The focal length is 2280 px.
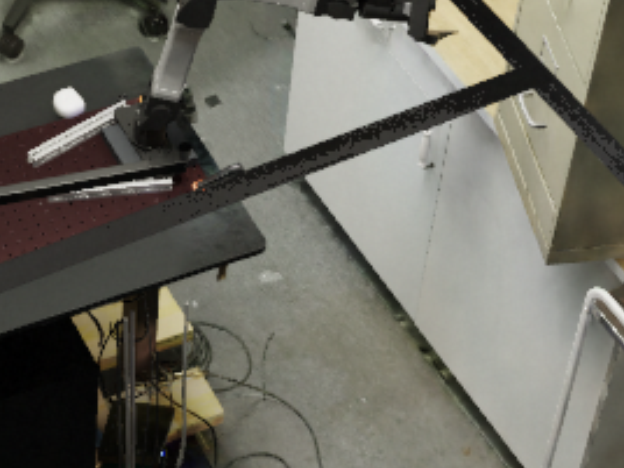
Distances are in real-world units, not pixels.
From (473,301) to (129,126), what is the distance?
864 millimetres

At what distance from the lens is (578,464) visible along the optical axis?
15.215ft

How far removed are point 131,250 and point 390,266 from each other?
0.98 m

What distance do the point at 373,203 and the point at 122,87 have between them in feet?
2.52

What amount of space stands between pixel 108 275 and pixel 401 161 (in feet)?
2.98

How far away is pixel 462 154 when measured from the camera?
4657mm

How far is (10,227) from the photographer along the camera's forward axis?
4289 mm

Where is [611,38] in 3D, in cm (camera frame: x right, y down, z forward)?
(50.0, -32.7, 378.5)

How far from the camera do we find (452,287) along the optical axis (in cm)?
488.4

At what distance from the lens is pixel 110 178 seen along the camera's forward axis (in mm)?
3507

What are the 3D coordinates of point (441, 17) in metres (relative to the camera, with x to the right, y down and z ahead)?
(0.264, -0.442, 4.641)

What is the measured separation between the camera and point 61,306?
4.19m

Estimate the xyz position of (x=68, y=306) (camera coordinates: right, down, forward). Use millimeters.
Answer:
(-441, 130, 4188)

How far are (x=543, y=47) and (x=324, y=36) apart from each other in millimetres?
1041

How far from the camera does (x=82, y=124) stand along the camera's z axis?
4.45 meters

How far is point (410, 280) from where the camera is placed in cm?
505.9

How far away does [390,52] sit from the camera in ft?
15.74
